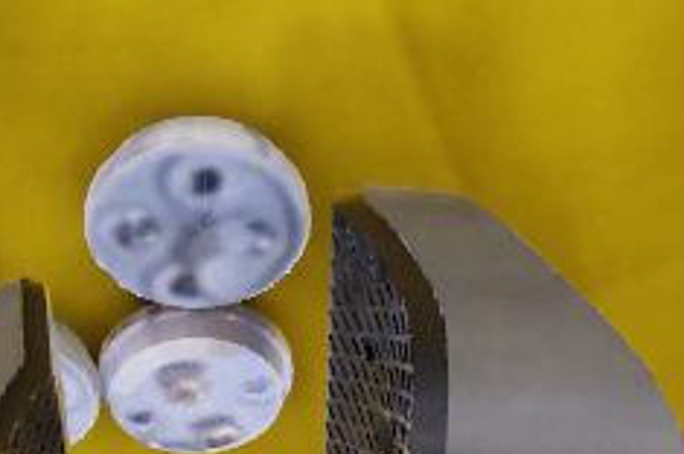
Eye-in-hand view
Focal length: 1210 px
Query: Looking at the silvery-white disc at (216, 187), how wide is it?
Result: 2.5cm
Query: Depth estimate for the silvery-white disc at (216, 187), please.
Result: 13.4cm
